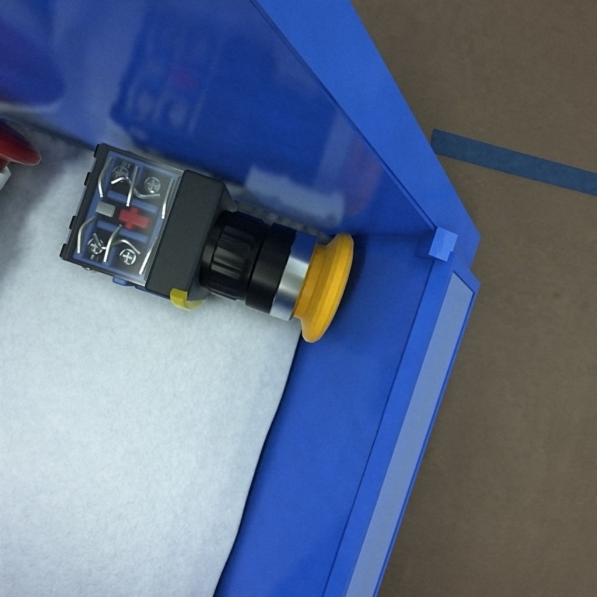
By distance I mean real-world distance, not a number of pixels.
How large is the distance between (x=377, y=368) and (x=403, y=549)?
12.9cm

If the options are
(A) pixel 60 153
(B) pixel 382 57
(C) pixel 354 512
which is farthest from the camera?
(B) pixel 382 57

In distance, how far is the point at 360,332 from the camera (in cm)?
11.7

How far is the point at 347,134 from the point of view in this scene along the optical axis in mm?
62

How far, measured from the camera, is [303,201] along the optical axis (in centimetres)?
11.1

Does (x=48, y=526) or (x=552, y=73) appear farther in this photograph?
(x=552, y=73)

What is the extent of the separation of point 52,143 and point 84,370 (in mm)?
80

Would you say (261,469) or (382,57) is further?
(382,57)

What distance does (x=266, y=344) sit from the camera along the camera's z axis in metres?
0.136

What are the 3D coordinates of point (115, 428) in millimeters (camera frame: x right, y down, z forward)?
(-66, 47, 132)

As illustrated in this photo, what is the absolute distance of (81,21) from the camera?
5.5 centimetres

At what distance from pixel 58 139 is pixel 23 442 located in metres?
0.107

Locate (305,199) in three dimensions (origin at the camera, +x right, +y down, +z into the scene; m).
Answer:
(0.002, -0.029, 0.108)

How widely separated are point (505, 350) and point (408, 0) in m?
0.173

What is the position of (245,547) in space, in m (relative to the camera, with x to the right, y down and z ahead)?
(-0.019, 0.091, 0.134)

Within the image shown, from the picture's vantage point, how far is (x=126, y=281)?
10.4cm

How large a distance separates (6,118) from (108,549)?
0.158m

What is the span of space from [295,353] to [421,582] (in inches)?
5.49

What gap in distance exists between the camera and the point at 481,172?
17.7 centimetres

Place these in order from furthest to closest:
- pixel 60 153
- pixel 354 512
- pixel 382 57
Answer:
pixel 382 57 → pixel 60 153 → pixel 354 512

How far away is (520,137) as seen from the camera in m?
0.179

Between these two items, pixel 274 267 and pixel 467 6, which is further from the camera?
pixel 467 6

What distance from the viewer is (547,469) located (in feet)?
0.608
